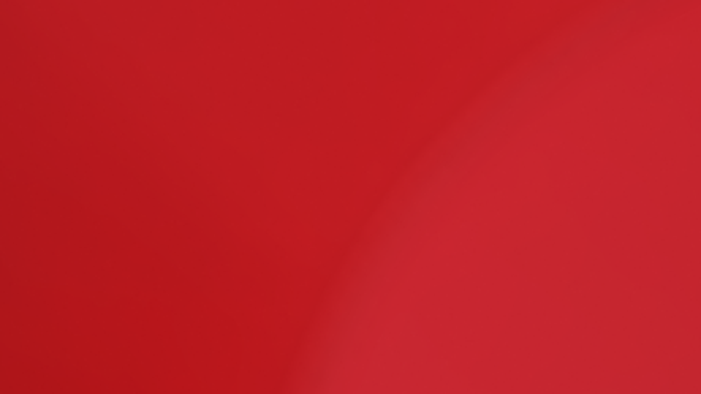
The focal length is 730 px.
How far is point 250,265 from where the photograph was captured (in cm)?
17.9

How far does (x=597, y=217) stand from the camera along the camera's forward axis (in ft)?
0.563

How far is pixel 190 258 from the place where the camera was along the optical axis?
0.559ft

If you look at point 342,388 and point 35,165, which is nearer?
point 35,165

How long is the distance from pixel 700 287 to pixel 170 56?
0.128 meters

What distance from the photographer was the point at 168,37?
0.175 meters

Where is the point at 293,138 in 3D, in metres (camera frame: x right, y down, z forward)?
(-0.015, -0.015, 0.189)

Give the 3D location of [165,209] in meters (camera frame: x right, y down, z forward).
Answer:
(-0.044, 0.003, 0.169)

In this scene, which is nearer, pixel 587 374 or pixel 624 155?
pixel 587 374

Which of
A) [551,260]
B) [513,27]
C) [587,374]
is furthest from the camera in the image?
[513,27]

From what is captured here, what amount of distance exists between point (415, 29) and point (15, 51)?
0.337 feet

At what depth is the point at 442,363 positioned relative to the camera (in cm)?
16.7

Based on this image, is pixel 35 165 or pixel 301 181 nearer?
pixel 35 165

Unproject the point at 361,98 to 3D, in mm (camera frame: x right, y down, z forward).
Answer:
(3, -27, 198)

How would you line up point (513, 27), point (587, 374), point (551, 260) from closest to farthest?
1. point (587, 374)
2. point (551, 260)
3. point (513, 27)

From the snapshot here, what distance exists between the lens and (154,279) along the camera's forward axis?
164 mm

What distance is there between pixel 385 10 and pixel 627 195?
7.9 centimetres

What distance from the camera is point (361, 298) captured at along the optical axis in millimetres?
190

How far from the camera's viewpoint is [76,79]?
0.162m

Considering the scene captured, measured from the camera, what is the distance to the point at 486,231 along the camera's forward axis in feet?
0.607

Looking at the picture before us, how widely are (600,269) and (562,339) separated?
0.060 ft

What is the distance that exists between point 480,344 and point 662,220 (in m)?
0.048
